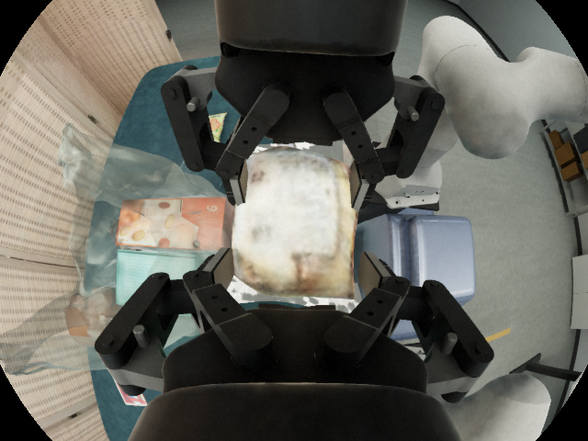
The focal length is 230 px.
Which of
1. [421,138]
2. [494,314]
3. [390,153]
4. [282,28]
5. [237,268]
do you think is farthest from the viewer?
[494,314]

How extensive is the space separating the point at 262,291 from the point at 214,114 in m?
0.581

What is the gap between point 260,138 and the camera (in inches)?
4.01

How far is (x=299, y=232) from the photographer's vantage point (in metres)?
0.146

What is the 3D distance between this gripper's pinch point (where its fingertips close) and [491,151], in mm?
241

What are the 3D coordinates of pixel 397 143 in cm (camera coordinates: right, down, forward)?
(6.6, -4.9, 12.8)

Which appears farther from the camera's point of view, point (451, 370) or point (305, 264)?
point (305, 264)

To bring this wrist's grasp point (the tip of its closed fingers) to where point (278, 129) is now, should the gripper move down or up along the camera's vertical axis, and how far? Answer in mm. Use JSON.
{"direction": "up", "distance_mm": 72}

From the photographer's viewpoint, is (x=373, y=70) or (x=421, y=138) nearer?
(x=373, y=70)

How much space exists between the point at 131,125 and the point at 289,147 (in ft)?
2.321

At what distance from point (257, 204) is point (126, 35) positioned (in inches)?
38.15

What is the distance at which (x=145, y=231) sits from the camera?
359 millimetres

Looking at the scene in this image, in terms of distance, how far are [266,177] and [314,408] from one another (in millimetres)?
145

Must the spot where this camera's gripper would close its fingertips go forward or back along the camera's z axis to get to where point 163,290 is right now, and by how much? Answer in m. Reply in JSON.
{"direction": "back", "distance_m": 0.064}

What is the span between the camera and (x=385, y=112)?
1.484m

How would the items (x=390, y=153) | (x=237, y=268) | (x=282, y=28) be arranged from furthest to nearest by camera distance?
(x=237, y=268)
(x=390, y=153)
(x=282, y=28)

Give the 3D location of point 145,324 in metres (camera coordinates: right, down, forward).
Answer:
(-0.057, 0.040, 0.068)

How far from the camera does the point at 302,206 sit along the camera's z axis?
5.87 inches

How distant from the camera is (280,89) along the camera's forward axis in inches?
3.16

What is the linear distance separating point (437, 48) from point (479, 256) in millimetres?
1608

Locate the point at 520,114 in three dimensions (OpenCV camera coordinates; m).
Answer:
(0.232, -0.109, 0.128)

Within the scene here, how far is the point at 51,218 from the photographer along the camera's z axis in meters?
0.420

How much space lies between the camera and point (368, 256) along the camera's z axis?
0.132 meters

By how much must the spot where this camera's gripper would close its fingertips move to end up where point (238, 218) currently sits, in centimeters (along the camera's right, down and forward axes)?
(-4.0, -2.9, 0.1)

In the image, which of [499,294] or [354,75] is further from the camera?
[499,294]

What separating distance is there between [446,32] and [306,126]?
298 mm

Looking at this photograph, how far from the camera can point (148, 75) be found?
2.052ft
